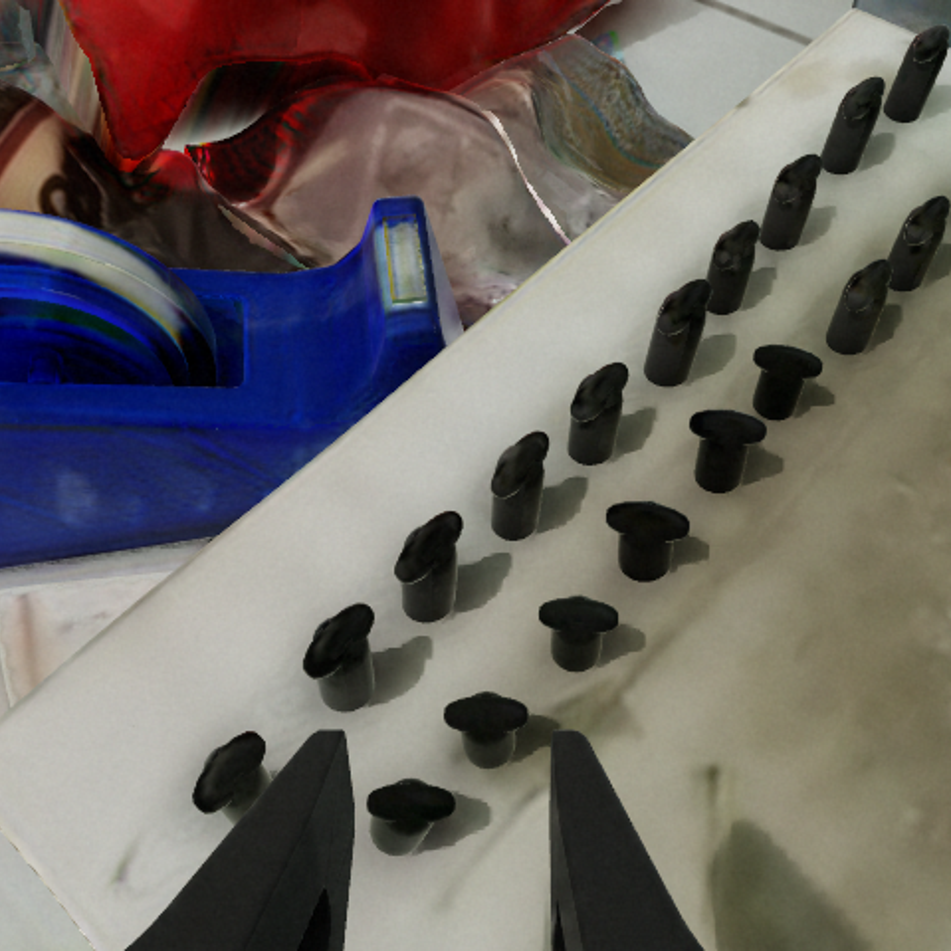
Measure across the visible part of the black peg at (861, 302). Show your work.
True span ≈ 2.2 cm
Edges: (841, 354), (879, 259)
Span in the image = √((879 - 841)² + (354 - 259)²) = 102 px
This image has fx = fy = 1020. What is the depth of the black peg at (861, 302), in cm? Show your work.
Depth = focal length × true span / span in the image = 1020 × 2.2 / 102 = 22.0 cm
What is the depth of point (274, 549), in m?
0.201
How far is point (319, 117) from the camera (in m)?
0.374
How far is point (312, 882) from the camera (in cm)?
8.7
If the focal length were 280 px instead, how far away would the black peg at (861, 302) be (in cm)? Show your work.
Depth = focal length × true span / span in the image = 280 × 2.2 / 102 = 6.0 cm
